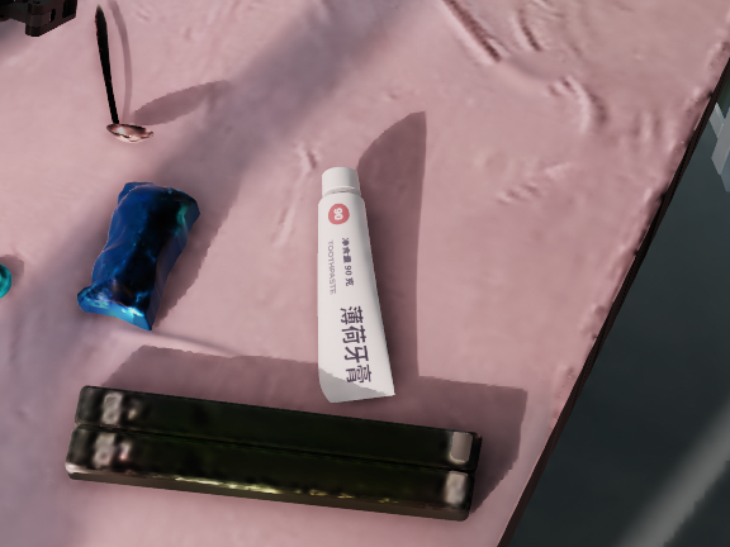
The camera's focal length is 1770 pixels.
The real-world distance between the white toothpaste tube near column 346, row 239 and the spoon near column 128, row 134 is approximately 19.4 centimeters.
From where the picture was taken, the black folded stand near column 140, row 456 is about 117.1 centimeters away.
From where the picture was taken, the spoon near column 128, row 134 is about 132.6 centimeters away.
As for the surface at column 152, row 424 and the surface at column 104, row 28, the farther away is the surface at column 104, row 28.
The white toothpaste tube near column 346, row 239 appears at a camera distance of 125.9 centimeters.
The camera sees the small blue packet near column 143, row 260 at a depth of 124.0 centimeters.
